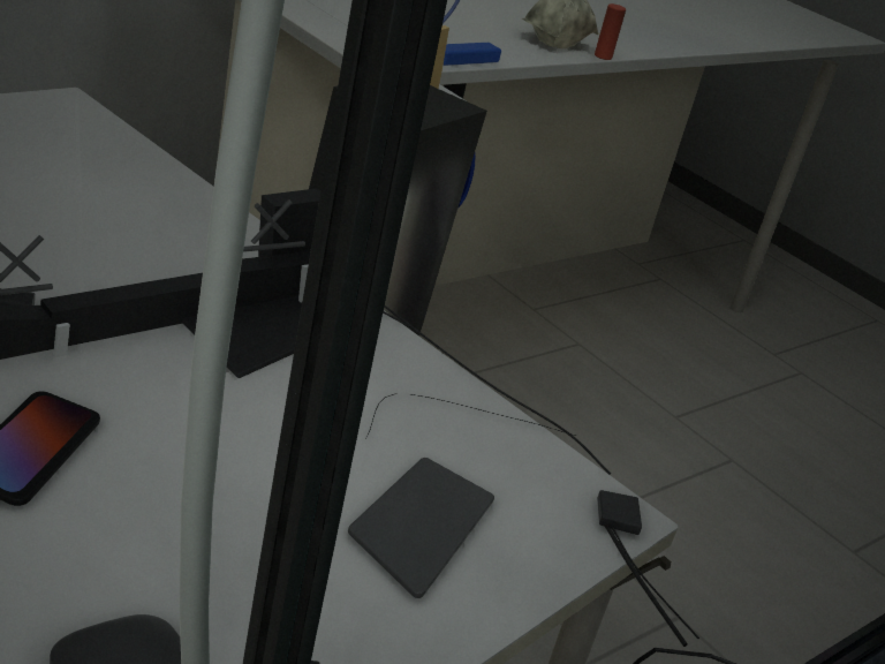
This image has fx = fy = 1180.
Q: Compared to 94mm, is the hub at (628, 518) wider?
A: no
